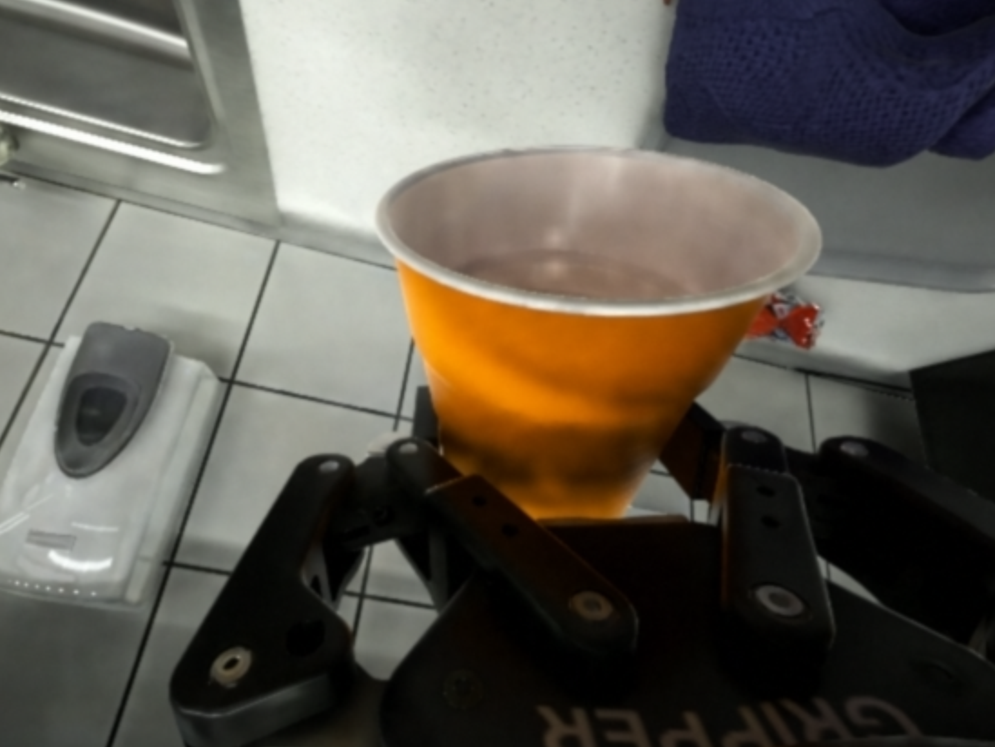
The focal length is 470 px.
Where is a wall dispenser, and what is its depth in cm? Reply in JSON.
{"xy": [122, 363], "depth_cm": 43.4}
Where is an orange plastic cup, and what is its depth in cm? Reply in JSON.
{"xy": [508, 296], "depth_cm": 7.5}
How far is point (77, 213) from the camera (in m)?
0.584
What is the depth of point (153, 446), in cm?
43.6
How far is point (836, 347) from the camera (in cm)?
64.1
